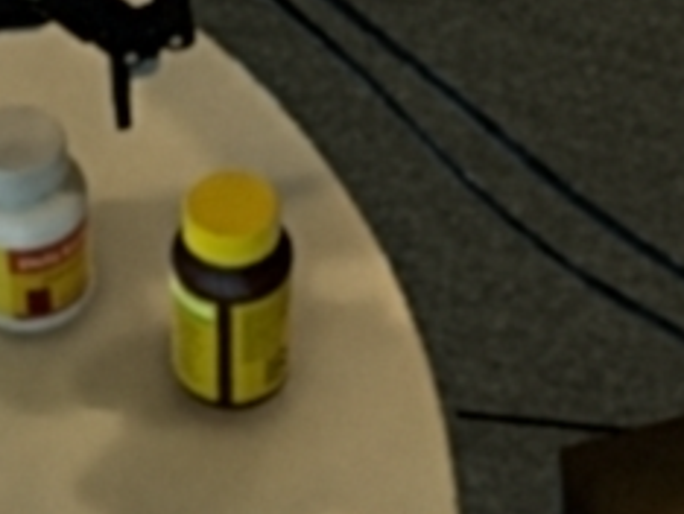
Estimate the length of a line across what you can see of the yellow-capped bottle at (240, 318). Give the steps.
True size: about 4.9 cm
Opposite edges: (172, 318), (292, 318)
Apparent size = 292 - 172 = 120 px
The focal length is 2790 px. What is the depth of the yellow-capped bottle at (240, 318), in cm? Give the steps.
Distance = focal length * true size / apparent size = 2790 * 4.9 / 120 = 113.9 cm
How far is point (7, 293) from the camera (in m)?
1.18
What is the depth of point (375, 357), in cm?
121.0
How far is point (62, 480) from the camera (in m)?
1.16
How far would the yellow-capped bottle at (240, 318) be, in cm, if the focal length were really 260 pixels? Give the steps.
Distance = focal length * true size / apparent size = 260 * 4.9 / 120 = 10.6 cm
